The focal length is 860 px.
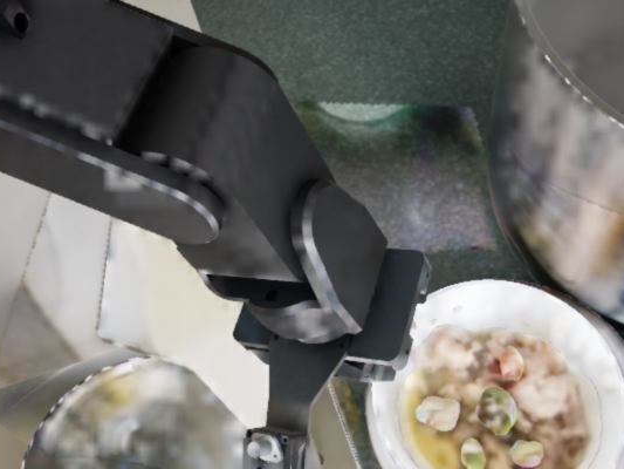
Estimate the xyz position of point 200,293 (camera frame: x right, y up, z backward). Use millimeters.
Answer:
(-112, -59, -861)

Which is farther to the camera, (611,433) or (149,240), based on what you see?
(149,240)

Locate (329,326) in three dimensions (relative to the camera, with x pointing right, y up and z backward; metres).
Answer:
(0.009, -0.046, -0.428)

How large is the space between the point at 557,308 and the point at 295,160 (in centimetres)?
25.0

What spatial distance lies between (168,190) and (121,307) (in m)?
0.55

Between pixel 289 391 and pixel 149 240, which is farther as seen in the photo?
pixel 149 240

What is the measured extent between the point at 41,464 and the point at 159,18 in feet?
2.44

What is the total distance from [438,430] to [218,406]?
1.703 ft

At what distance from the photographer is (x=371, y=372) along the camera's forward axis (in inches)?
18.40

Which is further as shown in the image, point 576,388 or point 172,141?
point 576,388

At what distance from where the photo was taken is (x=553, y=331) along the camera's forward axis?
0.56 meters

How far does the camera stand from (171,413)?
105.2cm

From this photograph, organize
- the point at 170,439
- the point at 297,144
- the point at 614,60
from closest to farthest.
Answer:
1. the point at 297,144
2. the point at 614,60
3. the point at 170,439

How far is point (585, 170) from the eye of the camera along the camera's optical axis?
0.47m

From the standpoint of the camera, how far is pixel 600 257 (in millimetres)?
517

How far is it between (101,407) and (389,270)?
0.66 m

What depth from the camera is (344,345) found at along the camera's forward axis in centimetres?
44.7

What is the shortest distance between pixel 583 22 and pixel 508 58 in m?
0.21

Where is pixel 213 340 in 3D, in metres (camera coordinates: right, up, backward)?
(-0.096, -0.103, -0.835)

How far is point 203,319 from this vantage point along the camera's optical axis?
0.85m

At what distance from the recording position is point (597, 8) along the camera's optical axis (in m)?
0.69

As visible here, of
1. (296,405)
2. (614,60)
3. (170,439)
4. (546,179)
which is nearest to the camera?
(296,405)

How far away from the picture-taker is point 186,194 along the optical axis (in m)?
0.33
